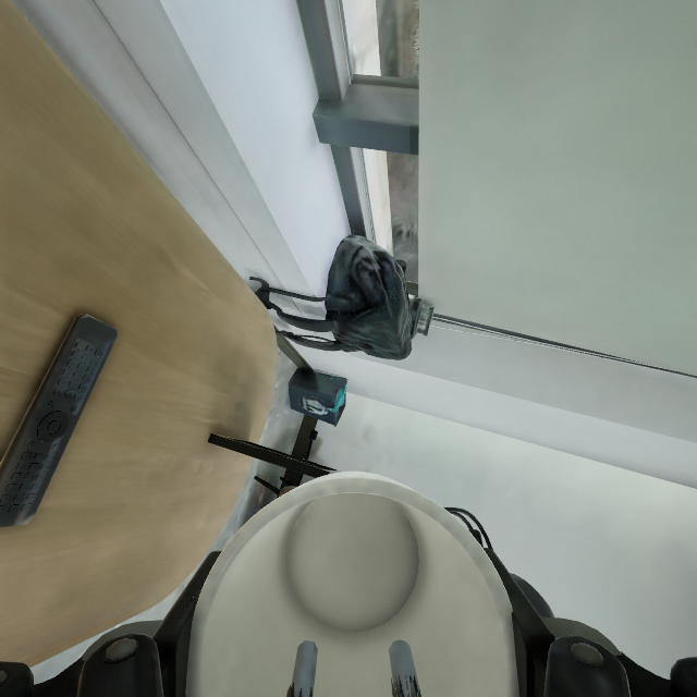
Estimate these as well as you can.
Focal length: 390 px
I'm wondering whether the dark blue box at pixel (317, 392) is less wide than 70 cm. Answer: yes
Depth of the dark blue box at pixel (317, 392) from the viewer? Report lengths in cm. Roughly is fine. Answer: 210 cm
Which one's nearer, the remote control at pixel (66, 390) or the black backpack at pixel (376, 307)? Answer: the remote control
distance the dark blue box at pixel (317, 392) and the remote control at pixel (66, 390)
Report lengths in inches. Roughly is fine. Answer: 70 in
